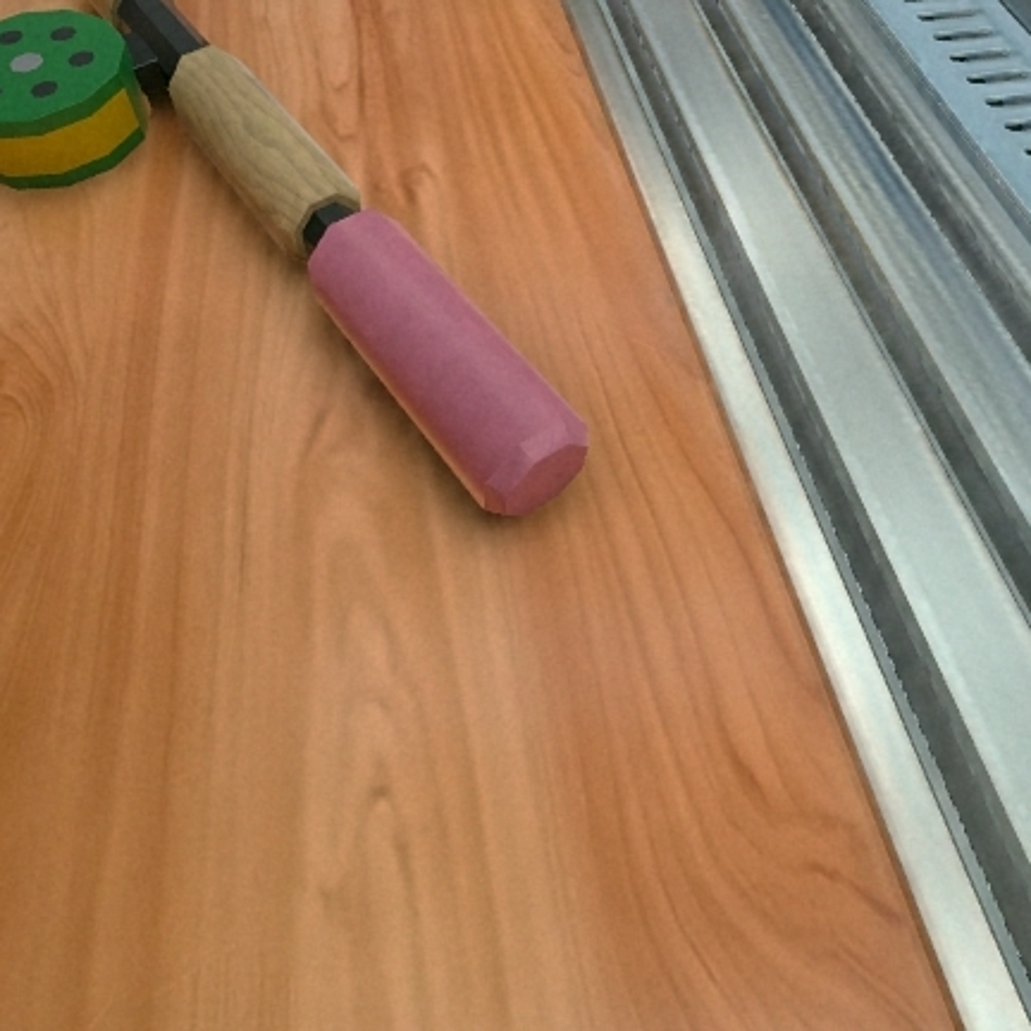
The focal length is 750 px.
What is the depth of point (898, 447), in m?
0.159
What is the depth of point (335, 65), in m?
0.236
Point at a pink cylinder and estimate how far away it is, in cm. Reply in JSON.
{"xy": [499, 404], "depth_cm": 14.0}
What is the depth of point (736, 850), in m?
0.124
